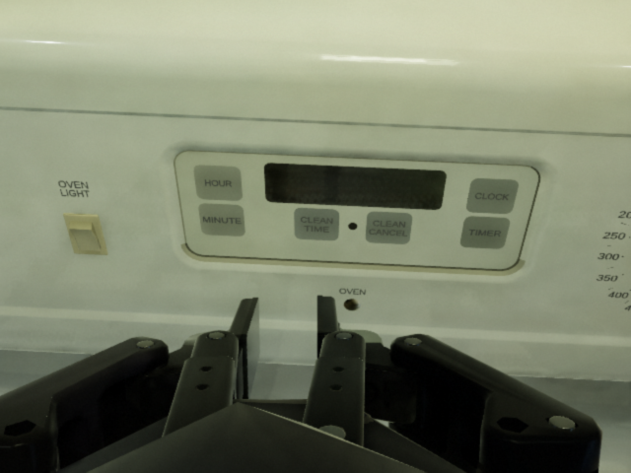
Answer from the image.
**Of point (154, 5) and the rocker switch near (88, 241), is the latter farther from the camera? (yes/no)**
yes

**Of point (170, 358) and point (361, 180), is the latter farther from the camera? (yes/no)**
yes

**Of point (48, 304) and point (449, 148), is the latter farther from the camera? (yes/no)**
no

